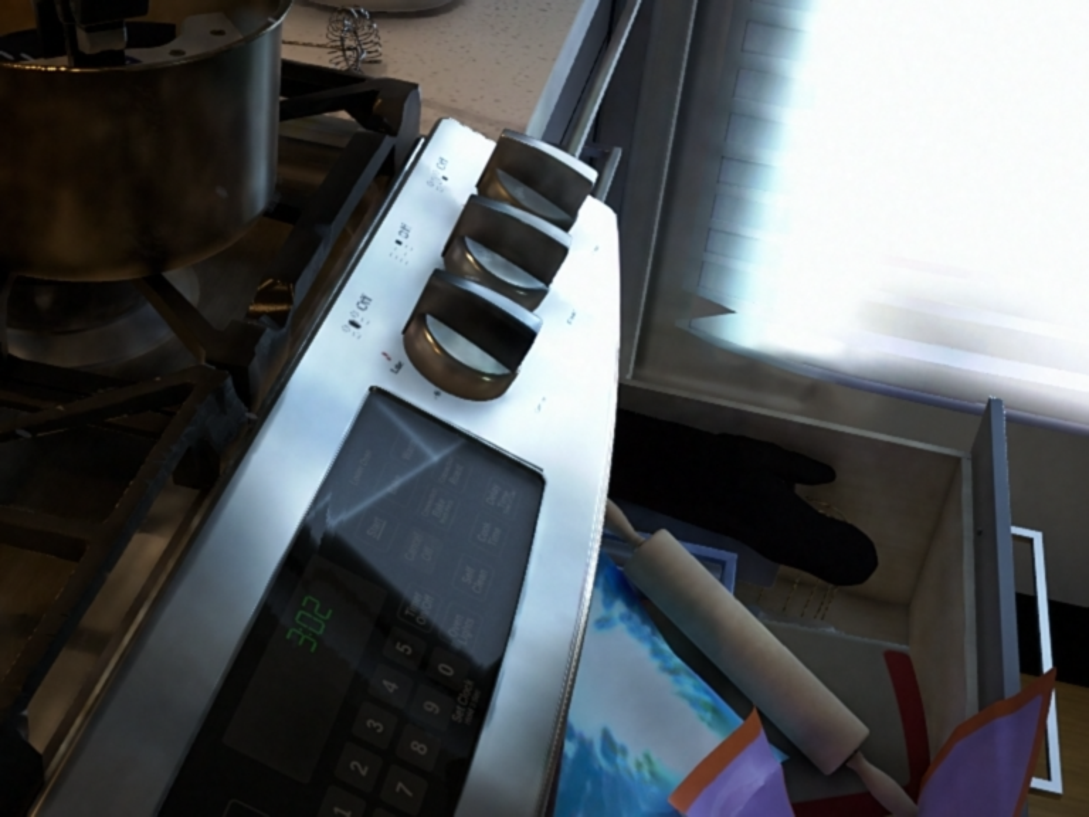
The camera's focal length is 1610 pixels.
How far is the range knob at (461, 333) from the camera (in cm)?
69.9
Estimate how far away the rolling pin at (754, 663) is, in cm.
148.0
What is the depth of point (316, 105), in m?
0.82
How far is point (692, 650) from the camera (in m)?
1.53
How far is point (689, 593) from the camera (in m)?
1.48
